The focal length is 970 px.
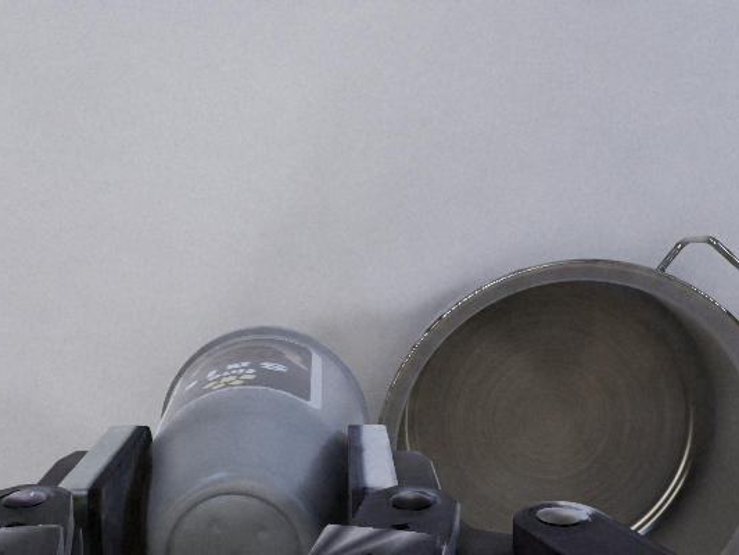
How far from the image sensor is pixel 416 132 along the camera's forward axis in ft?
0.87

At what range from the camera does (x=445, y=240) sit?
0.27 m

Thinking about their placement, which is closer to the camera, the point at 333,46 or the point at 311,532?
the point at 311,532

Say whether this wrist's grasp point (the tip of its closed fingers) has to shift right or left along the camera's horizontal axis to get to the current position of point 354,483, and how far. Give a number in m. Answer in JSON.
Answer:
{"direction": "right", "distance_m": 0.019}

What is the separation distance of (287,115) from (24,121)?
72 mm

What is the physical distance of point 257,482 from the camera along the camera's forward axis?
0.14 m

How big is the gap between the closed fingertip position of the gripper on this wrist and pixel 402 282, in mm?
109

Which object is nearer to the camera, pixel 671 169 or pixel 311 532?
pixel 311 532

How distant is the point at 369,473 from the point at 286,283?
13.5cm

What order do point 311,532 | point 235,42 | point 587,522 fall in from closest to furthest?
point 587,522 → point 311,532 → point 235,42

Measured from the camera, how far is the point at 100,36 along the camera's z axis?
0.26 metres

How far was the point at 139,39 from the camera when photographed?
10.20 inches

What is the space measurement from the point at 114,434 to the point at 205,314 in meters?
0.11

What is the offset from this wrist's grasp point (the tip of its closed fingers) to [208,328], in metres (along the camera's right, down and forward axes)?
(-0.024, -0.022, 0.100)

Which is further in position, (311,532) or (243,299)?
(243,299)

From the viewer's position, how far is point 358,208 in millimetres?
267

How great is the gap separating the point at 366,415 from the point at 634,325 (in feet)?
0.33

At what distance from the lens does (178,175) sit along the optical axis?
265mm

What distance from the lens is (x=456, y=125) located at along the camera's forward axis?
264 mm

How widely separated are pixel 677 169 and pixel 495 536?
16.8 centimetres

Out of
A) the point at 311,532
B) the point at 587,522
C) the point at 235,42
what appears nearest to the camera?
the point at 587,522

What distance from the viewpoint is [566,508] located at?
0.12 meters

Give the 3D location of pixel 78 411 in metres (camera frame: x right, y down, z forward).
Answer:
(-0.083, 0.038, 0.273)

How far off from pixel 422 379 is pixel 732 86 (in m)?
0.12

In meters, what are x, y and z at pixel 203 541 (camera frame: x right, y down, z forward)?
(-0.024, 0.039, 0.141)

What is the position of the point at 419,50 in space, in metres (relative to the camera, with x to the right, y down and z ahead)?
(0.013, -0.061, 0.261)

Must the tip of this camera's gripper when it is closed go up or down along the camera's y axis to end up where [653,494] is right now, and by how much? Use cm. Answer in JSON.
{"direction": "down", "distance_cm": 2.6}
